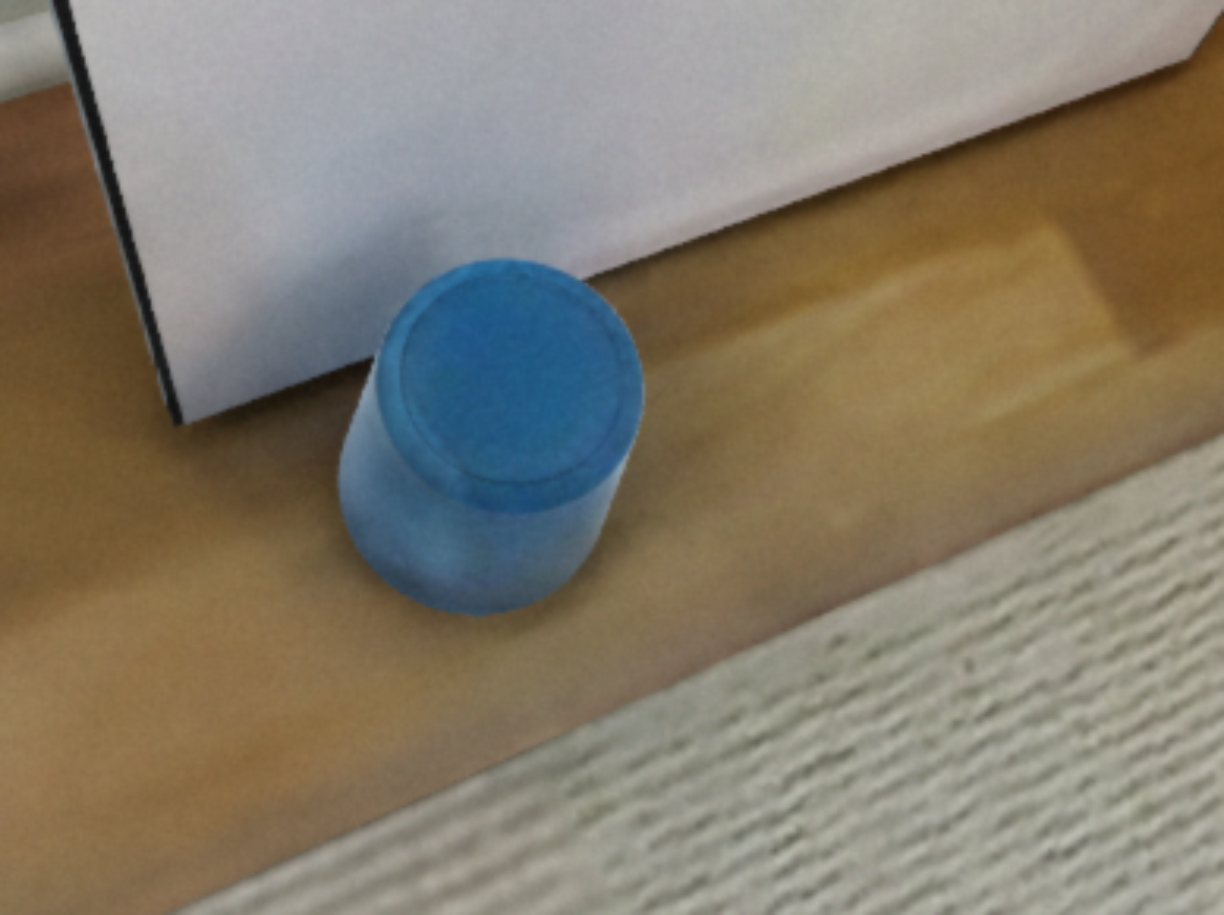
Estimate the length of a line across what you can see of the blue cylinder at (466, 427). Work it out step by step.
Real span ≈ 6.2 cm
Endpoints: (365, 389), (618, 484)
Span in the image = √((618 − 365)² + (484 − 389)²) = 270 px
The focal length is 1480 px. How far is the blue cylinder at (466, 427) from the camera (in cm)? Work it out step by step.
Distance = focal length × real span / span in the image = 1480 × 6.2 / 270 = 34.0 cm
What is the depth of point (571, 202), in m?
0.382
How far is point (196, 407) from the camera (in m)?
0.386
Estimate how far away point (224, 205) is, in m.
0.317
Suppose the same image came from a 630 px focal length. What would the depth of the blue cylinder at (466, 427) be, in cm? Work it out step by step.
Distance = focal length × real span / span in the image = 630 × 6.2 / 270 = 14.5 cm
